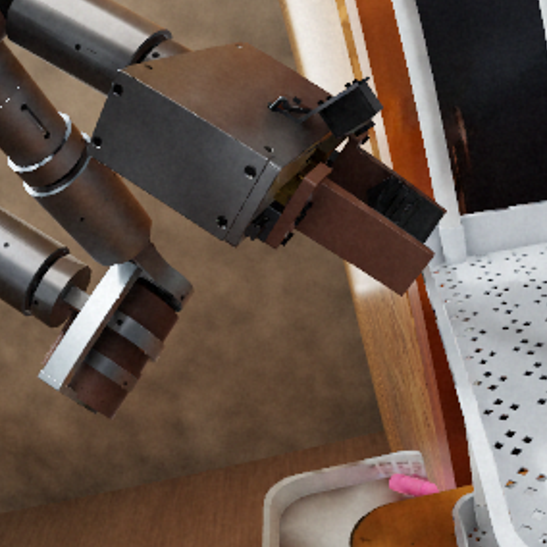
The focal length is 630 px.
From the viewpoint of this photo, pixel (31, 405) is 1.9 meters away.
The distance of pixel (31, 405) from pixel (122, 505) is about 0.4 meters.
Taking depth into account, pixel (153, 85) and pixel (64, 507) are 2.0 meters apart.
Taking depth into account, pixel (122, 347) and pixel (120, 482) are 1.6 meters apart.
Pixel (74, 416) appears at a camera distance of 1.9 meters.
Looking through the camera, pixel (122, 505) is about 1.9 meters away.
Looking at pixel (122, 347) and pixel (64, 507), the one further back is pixel (64, 507).
From the look of it, pixel (120, 482) is 2.0 meters from the camera.
